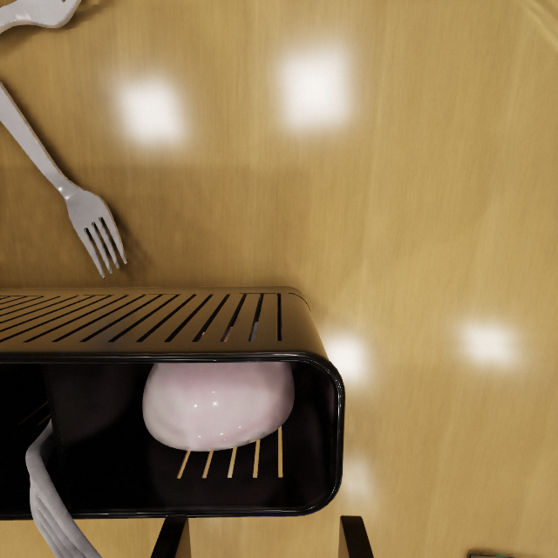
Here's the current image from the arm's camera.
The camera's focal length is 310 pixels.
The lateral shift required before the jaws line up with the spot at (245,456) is 9 millimetres left.
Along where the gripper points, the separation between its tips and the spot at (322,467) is 12 millimetres.
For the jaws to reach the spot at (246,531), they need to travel 22 millimetres left, 147 millimetres down and 114 millimetres forward.
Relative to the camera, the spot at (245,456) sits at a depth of 131 millimetres.
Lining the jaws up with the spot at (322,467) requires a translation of 21 millimetres right and 13 millimetres up.
